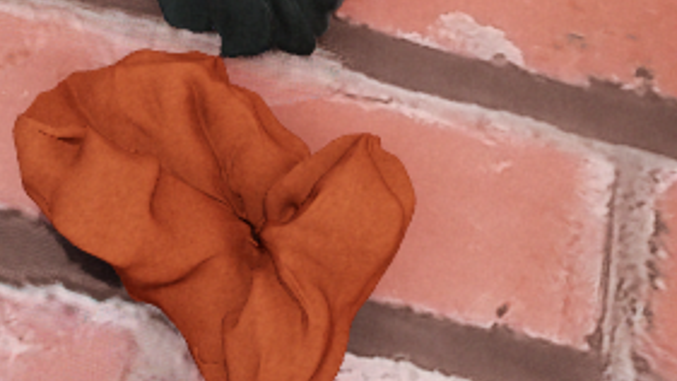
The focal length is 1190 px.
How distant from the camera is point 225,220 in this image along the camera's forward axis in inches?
11.00

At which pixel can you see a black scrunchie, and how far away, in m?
[242, 25], 0.319 m

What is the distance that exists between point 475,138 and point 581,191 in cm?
3.1

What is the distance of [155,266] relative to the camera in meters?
0.262

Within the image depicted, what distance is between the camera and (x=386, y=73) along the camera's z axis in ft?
1.096

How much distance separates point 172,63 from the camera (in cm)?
28.5

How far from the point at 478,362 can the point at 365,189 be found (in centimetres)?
6.7

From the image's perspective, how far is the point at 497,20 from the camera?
0.346m

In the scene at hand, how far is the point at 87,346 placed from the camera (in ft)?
0.970

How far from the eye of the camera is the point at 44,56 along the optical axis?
0.318 metres

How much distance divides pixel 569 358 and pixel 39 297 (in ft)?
0.446

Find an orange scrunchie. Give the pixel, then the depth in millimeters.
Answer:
[116,153], 253 millimeters

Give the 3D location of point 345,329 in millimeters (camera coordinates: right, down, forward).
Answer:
(1, 32, 287)

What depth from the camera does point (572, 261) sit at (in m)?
0.326

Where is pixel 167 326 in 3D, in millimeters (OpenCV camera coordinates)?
(-43, 34, 301)
